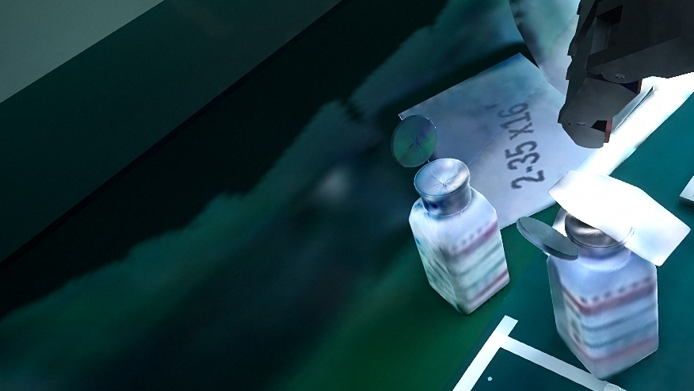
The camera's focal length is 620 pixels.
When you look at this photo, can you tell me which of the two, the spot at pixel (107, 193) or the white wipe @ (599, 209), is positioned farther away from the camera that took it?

spot at pixel (107, 193)

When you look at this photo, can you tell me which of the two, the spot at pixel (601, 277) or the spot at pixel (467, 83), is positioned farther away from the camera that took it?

spot at pixel (467, 83)

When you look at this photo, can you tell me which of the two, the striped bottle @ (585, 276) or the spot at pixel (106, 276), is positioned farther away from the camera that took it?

spot at pixel (106, 276)

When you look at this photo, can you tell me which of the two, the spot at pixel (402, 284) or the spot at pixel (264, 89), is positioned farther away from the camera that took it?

spot at pixel (264, 89)

